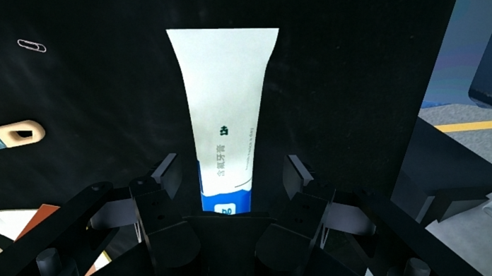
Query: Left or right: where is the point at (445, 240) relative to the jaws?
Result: right
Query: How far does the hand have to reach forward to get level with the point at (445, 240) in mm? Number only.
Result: 123
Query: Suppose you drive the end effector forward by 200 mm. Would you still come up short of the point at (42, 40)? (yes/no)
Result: No.
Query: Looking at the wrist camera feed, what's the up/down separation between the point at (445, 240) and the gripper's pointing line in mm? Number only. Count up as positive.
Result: -169
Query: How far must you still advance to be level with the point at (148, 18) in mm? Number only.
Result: 84
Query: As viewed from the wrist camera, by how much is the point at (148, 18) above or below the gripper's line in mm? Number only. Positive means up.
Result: 113
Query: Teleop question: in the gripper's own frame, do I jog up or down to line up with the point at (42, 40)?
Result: up
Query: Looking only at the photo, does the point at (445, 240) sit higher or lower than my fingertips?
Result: Lower.
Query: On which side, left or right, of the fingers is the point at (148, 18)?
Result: left
